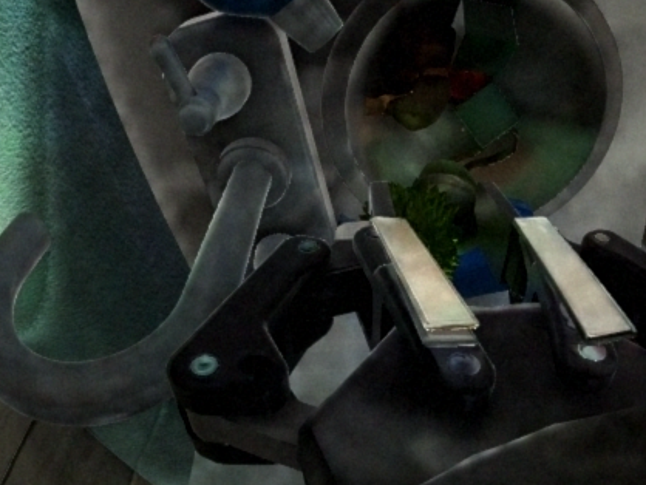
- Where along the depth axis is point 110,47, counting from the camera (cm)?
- 20 cm
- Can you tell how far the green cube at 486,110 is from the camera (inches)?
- 10 in
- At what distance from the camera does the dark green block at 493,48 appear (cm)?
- 22 cm
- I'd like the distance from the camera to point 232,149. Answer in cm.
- 21 cm
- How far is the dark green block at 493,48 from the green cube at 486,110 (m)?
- 0.04 m
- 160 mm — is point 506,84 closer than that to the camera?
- No
